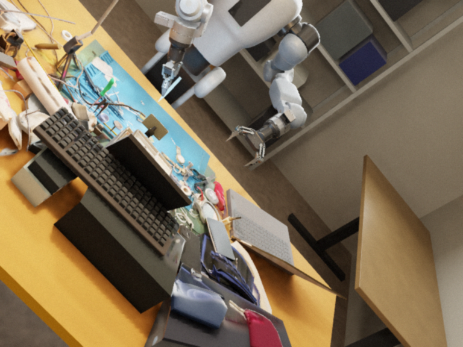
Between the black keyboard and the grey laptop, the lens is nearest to the black keyboard.
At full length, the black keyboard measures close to 0.42 m.
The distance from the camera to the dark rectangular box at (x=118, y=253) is 1.23 m.
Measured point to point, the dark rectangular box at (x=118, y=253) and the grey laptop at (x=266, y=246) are 0.77 m apart.
